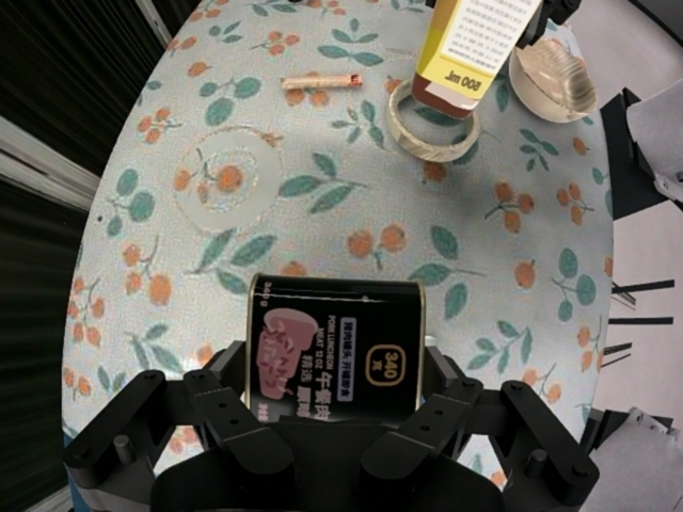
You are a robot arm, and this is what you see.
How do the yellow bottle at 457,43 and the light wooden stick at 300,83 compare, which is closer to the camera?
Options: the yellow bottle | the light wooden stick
the yellow bottle
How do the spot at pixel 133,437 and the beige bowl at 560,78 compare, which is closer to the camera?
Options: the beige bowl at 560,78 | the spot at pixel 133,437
the spot at pixel 133,437
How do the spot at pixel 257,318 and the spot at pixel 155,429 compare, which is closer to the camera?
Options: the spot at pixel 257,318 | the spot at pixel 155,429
the spot at pixel 155,429
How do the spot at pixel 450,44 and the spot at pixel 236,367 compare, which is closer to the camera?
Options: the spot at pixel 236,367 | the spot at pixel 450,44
the spot at pixel 236,367
